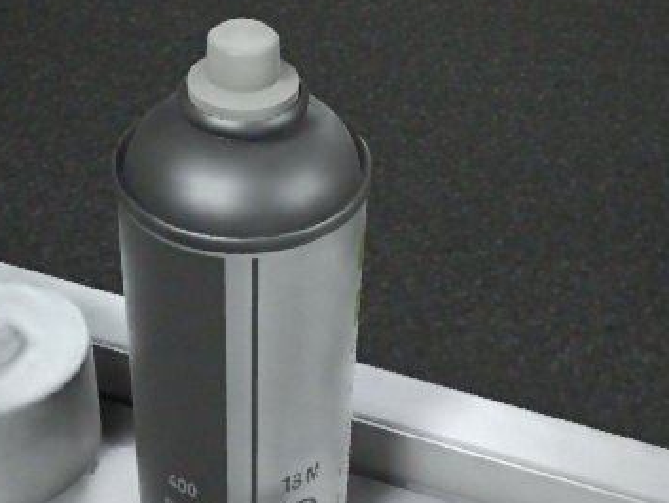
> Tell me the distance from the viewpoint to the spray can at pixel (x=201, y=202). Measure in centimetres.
33.0 cm
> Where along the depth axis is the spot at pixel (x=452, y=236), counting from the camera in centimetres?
162.3 cm
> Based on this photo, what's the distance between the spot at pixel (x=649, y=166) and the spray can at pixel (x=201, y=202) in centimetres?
149.7 cm
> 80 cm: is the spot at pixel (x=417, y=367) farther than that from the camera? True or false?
true
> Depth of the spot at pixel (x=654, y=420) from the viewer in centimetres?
140.3 cm
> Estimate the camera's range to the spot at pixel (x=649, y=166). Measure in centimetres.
175.6 cm
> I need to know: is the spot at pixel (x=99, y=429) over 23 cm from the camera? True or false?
true
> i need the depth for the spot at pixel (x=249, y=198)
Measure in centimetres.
33.0 cm
